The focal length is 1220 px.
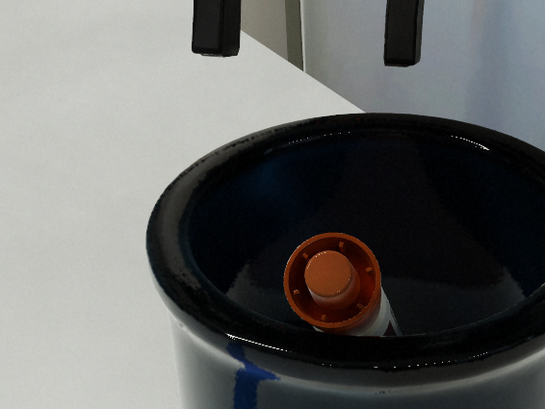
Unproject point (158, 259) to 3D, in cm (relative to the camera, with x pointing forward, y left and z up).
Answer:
(26.5, 2.5, -1.2)

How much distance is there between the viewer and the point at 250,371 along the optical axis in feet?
0.804

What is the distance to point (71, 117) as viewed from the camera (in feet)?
1.714

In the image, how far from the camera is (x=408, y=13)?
266 mm

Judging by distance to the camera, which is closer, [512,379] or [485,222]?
[512,379]

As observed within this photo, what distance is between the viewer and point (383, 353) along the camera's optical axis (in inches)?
9.21

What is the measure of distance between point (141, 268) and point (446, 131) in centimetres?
15.2

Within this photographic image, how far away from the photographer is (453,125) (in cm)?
31.0

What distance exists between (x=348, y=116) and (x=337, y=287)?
0.322ft

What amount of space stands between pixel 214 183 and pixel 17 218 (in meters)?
0.181

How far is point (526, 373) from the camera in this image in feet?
0.809

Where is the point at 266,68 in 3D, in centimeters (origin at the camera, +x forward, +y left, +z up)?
(55.5, 0.3, 6.2)

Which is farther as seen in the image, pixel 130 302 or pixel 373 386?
pixel 130 302

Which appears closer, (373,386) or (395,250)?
(373,386)

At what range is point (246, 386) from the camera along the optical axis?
250mm

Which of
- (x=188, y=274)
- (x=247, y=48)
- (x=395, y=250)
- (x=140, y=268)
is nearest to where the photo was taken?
(x=188, y=274)

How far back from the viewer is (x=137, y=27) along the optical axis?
1.975 feet

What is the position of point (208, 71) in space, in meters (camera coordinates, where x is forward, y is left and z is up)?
(0.555, 0.029, 0.061)

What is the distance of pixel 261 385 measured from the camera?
0.247 metres

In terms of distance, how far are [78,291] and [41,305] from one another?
1.4cm

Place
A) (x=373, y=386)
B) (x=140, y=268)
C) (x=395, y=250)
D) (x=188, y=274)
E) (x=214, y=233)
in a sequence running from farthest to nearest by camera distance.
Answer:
(x=140, y=268), (x=395, y=250), (x=214, y=233), (x=188, y=274), (x=373, y=386)

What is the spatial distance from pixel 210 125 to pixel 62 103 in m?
0.072

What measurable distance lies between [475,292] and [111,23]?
335 mm
